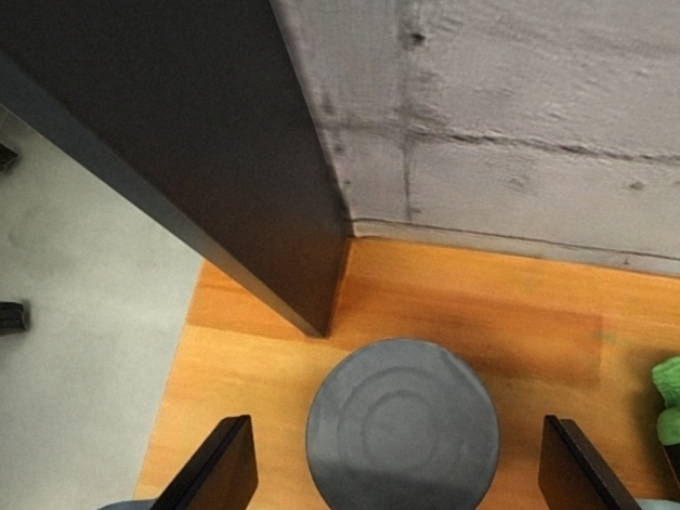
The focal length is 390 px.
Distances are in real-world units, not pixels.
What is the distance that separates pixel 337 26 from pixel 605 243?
0.111 metres

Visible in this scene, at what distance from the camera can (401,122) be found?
0.336ft

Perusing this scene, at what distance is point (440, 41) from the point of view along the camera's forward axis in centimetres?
7.9

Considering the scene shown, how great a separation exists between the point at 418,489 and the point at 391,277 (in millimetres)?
91

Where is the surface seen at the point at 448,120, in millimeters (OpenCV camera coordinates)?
(28, -32, 97)

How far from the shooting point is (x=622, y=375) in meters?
0.125

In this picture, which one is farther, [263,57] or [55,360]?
[55,360]

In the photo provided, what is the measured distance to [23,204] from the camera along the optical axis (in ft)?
3.180

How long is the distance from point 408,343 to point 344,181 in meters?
0.066

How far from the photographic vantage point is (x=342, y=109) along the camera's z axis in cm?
10.4

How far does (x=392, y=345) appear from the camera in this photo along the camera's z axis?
0.087m

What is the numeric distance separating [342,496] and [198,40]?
84 mm

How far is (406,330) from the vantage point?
0.148m

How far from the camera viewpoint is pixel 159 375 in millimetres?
775

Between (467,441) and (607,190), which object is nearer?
(467,441)

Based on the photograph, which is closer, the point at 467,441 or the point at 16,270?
the point at 467,441

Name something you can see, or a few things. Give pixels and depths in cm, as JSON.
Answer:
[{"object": "gray cylinder", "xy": [386, 416], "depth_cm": 8.2}]

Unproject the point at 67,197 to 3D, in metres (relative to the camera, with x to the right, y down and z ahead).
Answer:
(-0.549, -0.106, 0.955)
